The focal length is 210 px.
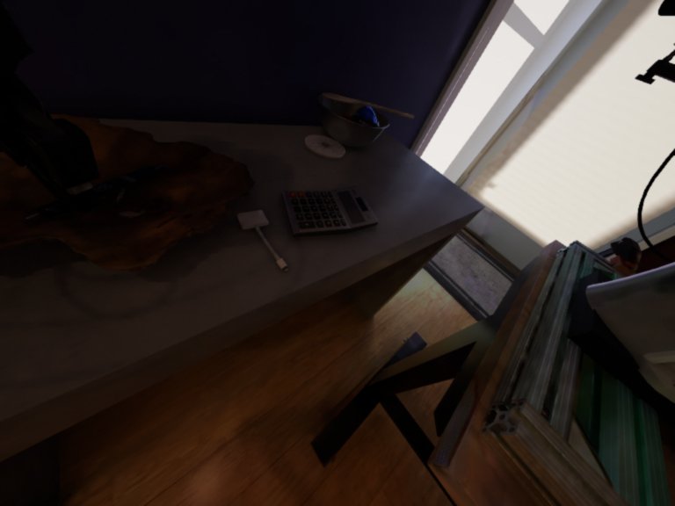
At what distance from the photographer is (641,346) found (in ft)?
0.724

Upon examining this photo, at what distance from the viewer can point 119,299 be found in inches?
8.01

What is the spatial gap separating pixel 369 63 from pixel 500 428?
31.29 inches

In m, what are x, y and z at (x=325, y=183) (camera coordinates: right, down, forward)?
(-0.024, -0.144, 0.430)

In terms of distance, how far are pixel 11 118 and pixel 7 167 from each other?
16.4 cm

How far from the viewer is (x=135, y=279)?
21.8 centimetres

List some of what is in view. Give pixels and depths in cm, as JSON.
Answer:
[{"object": "white round coaster", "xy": [313, 142], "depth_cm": 51.4}, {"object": "grey calculator", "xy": [317, 211], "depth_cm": 34.3}, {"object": "white cable adapter", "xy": [250, 222], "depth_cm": 29.8}, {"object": "wooden spoon", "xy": [329, 96], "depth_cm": 54.9}]

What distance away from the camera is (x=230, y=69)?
1.388 ft

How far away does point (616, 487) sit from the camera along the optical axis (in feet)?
0.533

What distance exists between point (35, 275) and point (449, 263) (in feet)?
5.840

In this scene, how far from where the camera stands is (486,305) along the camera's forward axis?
4.610ft

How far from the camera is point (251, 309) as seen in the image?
0.760 feet

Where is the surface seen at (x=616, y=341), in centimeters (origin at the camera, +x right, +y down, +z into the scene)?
(31.0, 9.8, 23.2)

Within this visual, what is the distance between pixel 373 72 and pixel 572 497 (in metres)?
0.842

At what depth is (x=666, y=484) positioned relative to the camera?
173 mm

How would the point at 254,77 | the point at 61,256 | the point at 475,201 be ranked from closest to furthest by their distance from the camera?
the point at 61,256 → the point at 254,77 → the point at 475,201

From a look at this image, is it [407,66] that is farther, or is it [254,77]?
[407,66]

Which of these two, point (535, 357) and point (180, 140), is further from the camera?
point (180, 140)
